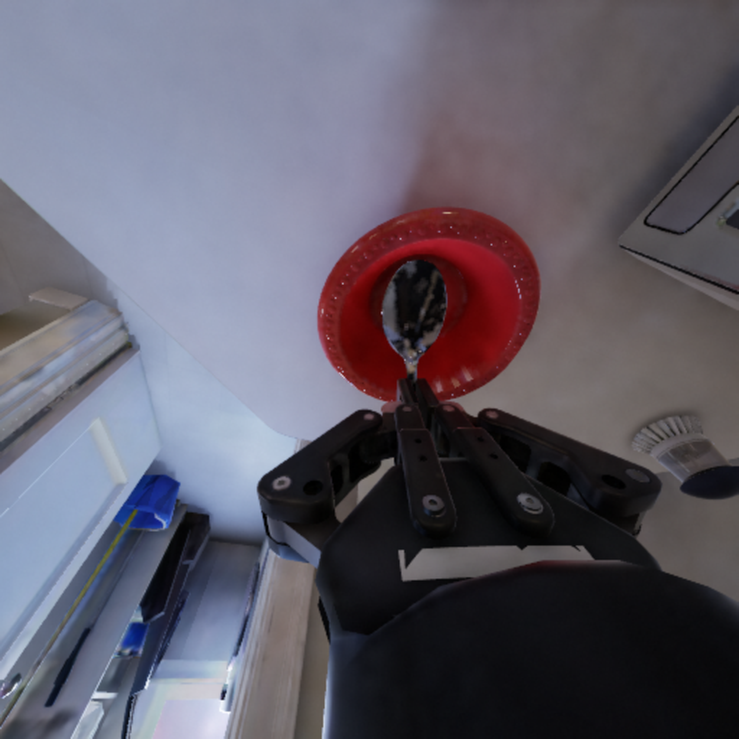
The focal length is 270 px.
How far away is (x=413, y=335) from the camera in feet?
0.538

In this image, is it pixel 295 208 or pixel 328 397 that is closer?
pixel 295 208

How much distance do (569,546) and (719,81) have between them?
254 mm

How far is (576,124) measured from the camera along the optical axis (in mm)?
154

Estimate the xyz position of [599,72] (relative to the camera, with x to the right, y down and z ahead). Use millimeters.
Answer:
(121, -156, 141)

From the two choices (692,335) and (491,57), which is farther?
(692,335)

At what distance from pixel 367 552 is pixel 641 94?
0.258m

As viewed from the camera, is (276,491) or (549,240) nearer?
(276,491)

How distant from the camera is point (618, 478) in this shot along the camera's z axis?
8.4cm

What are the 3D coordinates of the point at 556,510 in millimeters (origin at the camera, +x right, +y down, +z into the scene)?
(53, 40, 75)

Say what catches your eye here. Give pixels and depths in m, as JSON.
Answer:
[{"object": "dish scrub brush", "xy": [687, 438], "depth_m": 0.305}, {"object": "silver spoon", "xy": [414, 286], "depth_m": 0.146}]

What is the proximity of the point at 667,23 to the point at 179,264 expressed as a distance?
309 millimetres

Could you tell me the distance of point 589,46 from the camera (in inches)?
5.32

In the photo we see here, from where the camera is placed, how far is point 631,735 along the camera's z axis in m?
0.023

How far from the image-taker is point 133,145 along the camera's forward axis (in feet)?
0.514

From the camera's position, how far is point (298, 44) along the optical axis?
13.3 cm

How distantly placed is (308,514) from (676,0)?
274 mm

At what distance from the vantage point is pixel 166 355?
3.757ft
